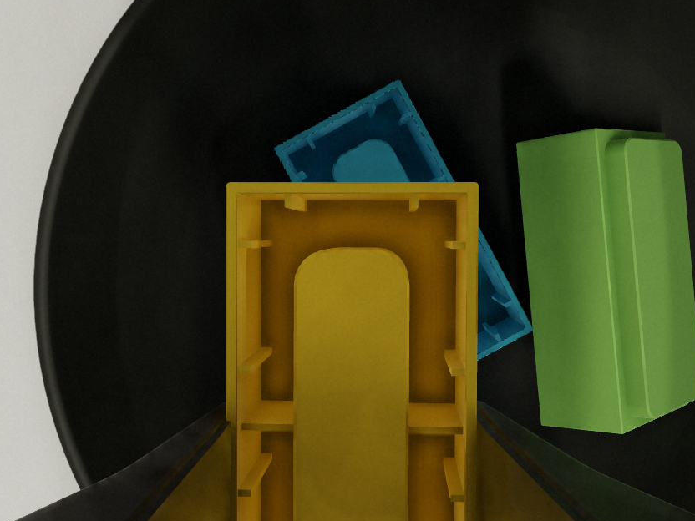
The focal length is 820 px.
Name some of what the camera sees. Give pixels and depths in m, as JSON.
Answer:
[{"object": "green building block", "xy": [585, 236], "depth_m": 0.172}, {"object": "yellow building block", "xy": [361, 425], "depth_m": 0.104}]

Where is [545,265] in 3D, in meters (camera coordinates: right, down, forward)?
(0.043, 0.001, 0.179)

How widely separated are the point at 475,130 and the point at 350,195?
0.108 metres

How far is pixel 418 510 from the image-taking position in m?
0.121

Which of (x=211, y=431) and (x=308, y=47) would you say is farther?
(x=308, y=47)

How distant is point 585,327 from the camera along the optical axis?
17.3 cm

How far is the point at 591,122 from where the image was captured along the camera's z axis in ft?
0.669

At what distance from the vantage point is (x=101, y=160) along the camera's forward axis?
0.160m

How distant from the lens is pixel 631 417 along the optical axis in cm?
17.2

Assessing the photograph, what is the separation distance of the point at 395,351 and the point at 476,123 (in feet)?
0.382

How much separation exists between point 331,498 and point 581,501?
0.043 m

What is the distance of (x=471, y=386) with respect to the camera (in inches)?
4.01

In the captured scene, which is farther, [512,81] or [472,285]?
[512,81]

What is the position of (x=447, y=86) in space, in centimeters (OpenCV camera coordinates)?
(2.5, -4.3, 20.5)

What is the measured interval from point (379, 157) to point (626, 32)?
6.5 centimetres

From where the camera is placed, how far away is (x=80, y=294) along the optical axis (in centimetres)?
16.0

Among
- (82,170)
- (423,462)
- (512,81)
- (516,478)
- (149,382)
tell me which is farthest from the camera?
(512,81)

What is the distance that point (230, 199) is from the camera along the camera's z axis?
103 millimetres
